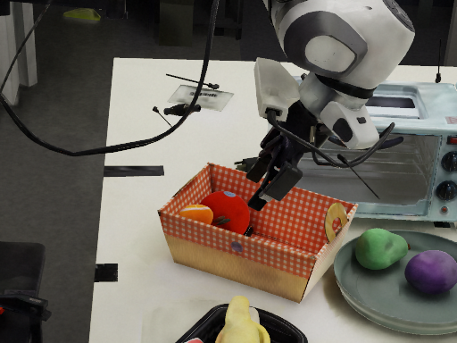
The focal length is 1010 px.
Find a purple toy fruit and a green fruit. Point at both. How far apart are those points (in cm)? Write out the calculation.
Purple toy fruit: at (440, 265), depth ≈ 151.3 cm
Green fruit: at (373, 257), depth ≈ 155.9 cm
Offset across the image ≈ 9.4 cm
Depth offset = 155.9 - 151.3 = 4.6 cm
Total distance = √(offset across the image² + depth offset²) = √(9.4² + 4.6²) = 10.5 cm
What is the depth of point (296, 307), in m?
1.507
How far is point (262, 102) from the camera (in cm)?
131.9
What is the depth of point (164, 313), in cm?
147.8
